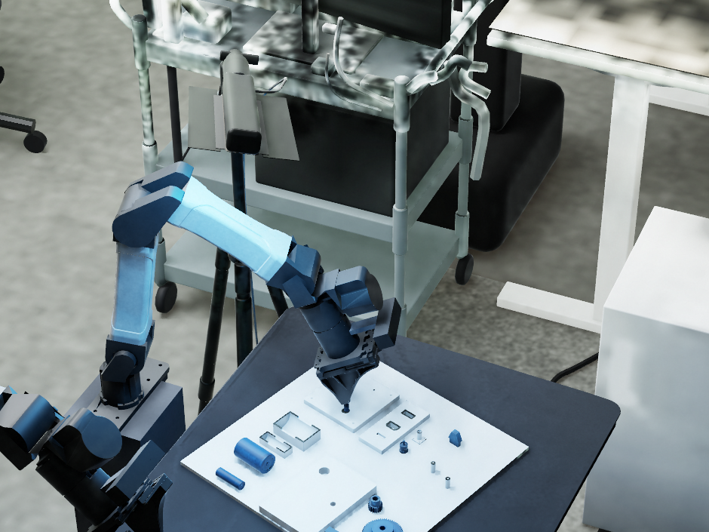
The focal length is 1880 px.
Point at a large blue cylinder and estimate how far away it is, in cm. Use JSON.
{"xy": [244, 451], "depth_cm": 289.2}
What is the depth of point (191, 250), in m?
4.35
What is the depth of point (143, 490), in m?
2.37
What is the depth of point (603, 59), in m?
3.89
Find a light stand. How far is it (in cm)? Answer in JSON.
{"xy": [233, 123], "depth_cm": 242.5}
